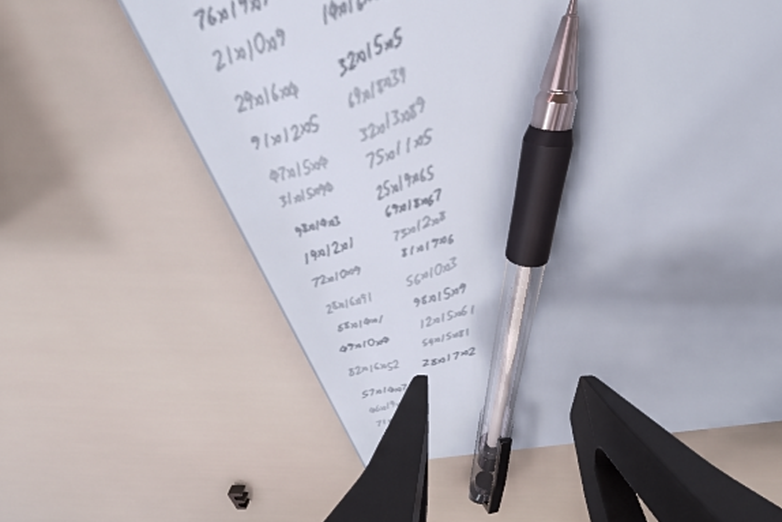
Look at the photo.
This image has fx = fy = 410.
Can you confirm pixel (96, 345) lies to the right of the end effector? No.
Estimate how far pixel (293, 457) sits to the left or right of the gripper tips. Answer in centimetres. A rough figure will do. 7 centimetres left.
The gripper tips — how far from the pen near (537, 188) (centimetres)? A rough figure will do. 5 centimetres.
